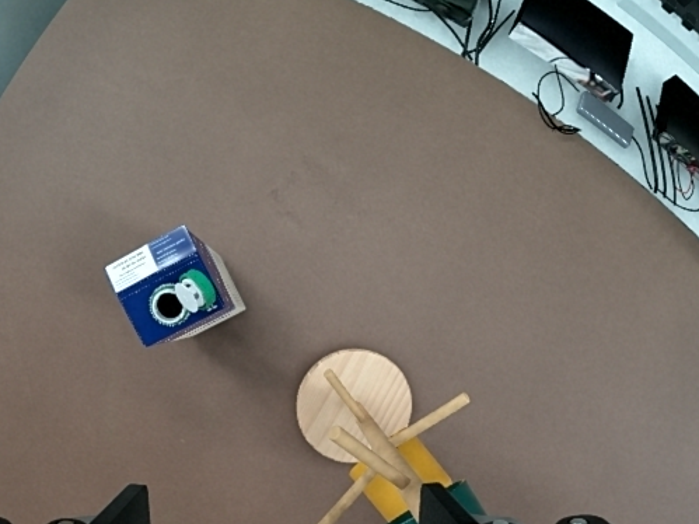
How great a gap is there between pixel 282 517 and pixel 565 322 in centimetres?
44.4

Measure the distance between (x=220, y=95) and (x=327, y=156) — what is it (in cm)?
15.8

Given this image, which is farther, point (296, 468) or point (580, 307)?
point (580, 307)

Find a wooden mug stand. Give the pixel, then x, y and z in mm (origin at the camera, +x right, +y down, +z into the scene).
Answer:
[349, 397], at (1, 121, 420)

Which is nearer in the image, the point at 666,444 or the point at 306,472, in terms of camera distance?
the point at 306,472

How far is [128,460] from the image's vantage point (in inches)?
20.08

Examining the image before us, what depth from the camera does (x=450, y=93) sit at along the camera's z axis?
24.09 inches

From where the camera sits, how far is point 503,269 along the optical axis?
0.594m

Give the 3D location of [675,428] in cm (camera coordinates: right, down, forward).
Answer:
(52.7, 24.6, 61.0)

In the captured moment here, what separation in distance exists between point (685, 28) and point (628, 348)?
0.593 meters

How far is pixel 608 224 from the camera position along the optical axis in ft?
2.045

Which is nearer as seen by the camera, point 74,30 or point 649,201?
point 74,30

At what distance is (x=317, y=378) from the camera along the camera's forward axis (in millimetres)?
530

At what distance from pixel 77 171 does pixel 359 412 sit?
45.5 centimetres

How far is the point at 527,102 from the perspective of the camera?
62.6cm

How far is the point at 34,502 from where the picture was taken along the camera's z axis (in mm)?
483

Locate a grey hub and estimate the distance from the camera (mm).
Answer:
(590, 111), 629 mm

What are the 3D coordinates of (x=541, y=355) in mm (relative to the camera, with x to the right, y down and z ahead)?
(254, 117, 589)

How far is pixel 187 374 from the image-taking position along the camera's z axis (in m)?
0.532
